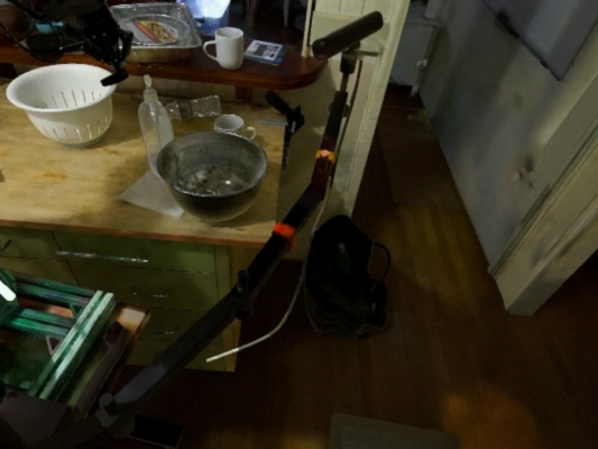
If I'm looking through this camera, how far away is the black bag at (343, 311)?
1577 mm
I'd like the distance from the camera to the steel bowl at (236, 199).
866 mm
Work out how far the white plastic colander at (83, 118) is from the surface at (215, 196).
487 mm
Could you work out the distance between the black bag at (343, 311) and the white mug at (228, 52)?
1035 mm
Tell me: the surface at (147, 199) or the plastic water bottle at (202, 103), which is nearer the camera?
The surface at (147, 199)
